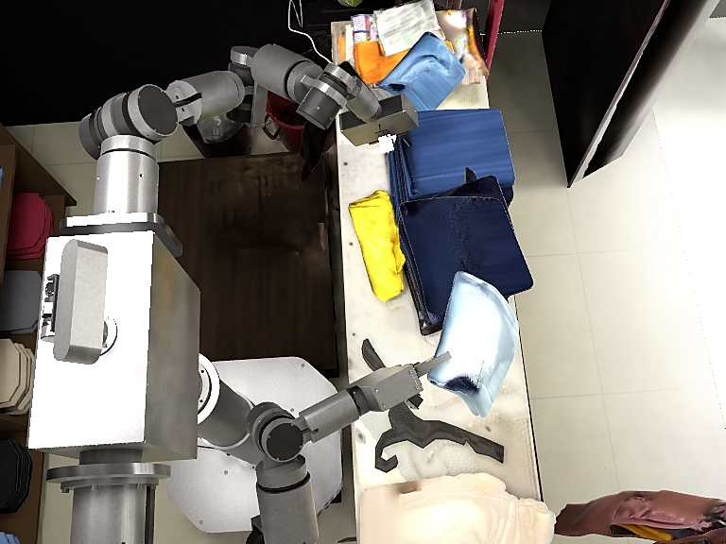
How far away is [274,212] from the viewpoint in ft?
9.56

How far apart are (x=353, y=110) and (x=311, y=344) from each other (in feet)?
4.88

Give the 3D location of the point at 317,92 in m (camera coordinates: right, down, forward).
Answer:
(-0.083, -0.326, 1.278)

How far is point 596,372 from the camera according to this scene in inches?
111.54

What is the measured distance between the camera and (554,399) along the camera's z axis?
2802 millimetres

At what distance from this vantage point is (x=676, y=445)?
2.73m

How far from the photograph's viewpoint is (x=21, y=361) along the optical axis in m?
2.64

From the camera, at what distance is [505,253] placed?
1.41m

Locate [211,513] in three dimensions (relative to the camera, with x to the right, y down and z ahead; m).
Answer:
(-0.501, 0.798, 2.334)

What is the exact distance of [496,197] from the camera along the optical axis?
4.751 ft

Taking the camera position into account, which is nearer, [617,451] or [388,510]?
[388,510]

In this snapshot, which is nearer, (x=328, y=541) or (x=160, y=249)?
(x=160, y=249)

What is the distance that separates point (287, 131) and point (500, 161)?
5.195 feet

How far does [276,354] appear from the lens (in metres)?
2.71

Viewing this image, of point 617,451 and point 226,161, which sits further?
point 226,161

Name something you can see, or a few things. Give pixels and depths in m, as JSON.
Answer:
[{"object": "orange cloth", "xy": [373, 63], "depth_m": 1.863}, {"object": "black hanger", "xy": [435, 429], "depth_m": 1.558}, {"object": "pale blue folded jeans", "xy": [483, 355], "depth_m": 1.180}, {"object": "yellow cloth", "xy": [376, 256], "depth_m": 1.684}]

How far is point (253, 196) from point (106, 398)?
2.01 meters

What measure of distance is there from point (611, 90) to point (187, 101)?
173.3cm
